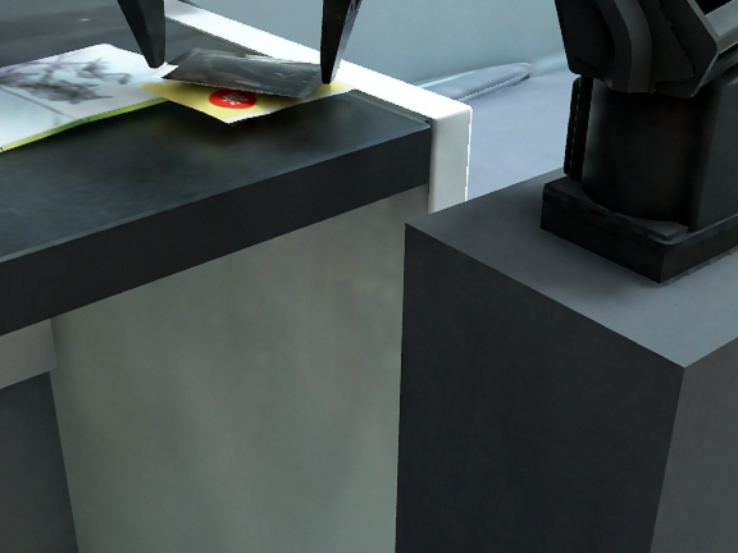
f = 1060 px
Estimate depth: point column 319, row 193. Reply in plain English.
The camera depth at point column 319, row 193 is 19.8 inches.

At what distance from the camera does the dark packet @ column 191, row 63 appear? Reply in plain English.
From the viewpoint of this photo, the dark packet @ column 191, row 63 is 21.6 inches away.

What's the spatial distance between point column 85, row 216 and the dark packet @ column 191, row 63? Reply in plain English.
A string stretched from point column 85, row 216 to the dark packet @ column 191, row 63 would measure 5.6 inches.

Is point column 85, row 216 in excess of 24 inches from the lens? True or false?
false

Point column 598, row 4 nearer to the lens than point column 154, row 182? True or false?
true

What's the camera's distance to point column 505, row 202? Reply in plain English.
Along the camera's viewing axis, point column 505, row 202 is 18.1 inches out.

